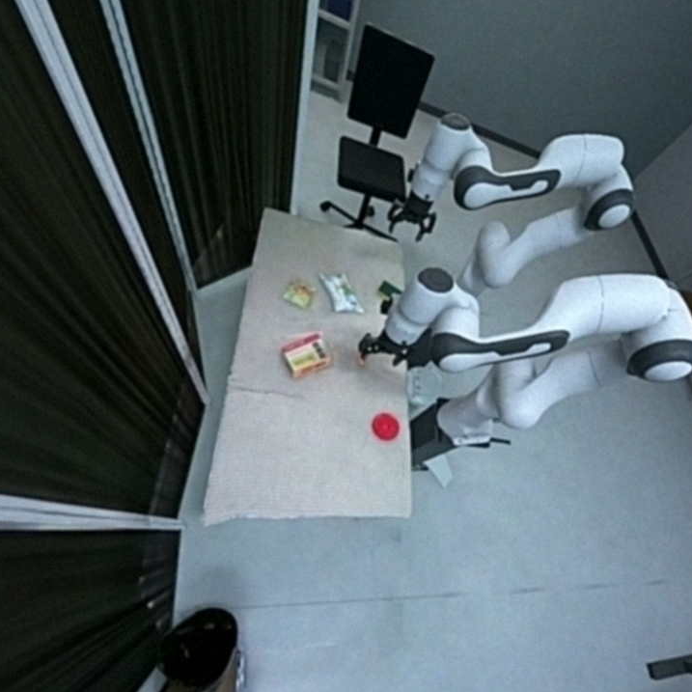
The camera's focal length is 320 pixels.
Q: Is the spot at pixel (349, 246) more in the foreground than the office chair at (382, 73)? True or false?
A: True.
Q: How far does the spot at pixel (14, 44) lie from the point of view of this shot? No need to be exact.
A: 0.5 m.
Q: How far from the camera would you say the spot at pixel (308, 67) is? No need to be exact.
A: 1.5 m.
Q: what's the real distance the spot at pixel (79, 472) to the office chair at (382, 73)
No need to be exact.
A: 2.4 m.
